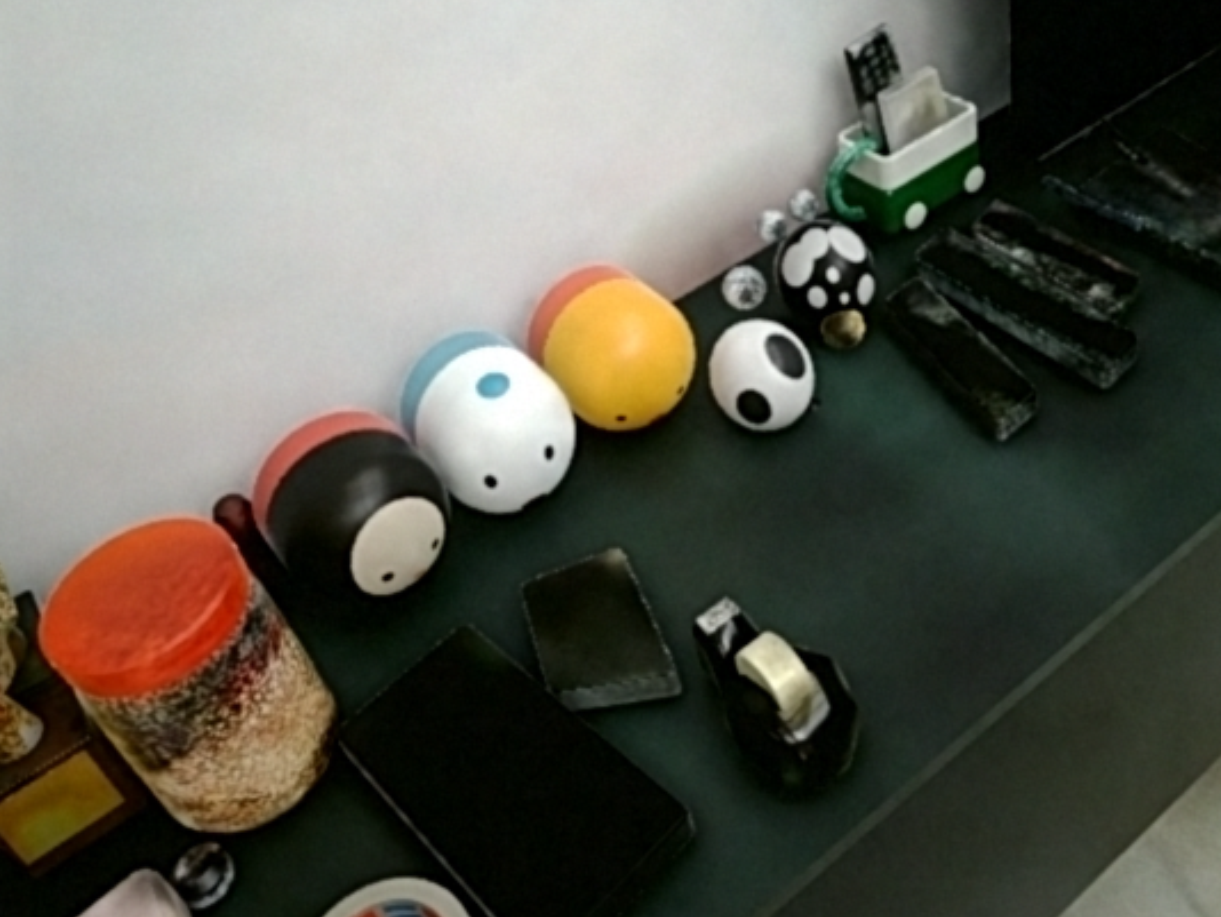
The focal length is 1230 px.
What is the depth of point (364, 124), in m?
0.795
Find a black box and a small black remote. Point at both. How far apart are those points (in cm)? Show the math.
Black box: pixel (483, 810), depth ≈ 66.3 cm
Small black remote: pixel (954, 362), depth ≈ 88.1 cm
Gap across the image ≈ 37.3 cm
Depth gap = 88.1 − 66.3 = 21.8 cm
Distance = √(gap across the image² + depth gap²) = √(37.3² + 21.8²) = 43.2 cm
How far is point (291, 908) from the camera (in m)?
0.660
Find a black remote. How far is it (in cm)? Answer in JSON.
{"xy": [1078, 323], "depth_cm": 89.0}
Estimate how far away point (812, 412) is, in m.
0.893
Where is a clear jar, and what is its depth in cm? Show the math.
Location: (261, 714)
Edges: (99, 546), (295, 804)
Apparent size = √((295 − 99)² + (804 − 546)²) = 324 px
True size ≈ 18.1 cm
Distance from the camera = focal length × true size ÷ apparent size = 1230 × 18.1 ÷ 324 = 68.7 cm
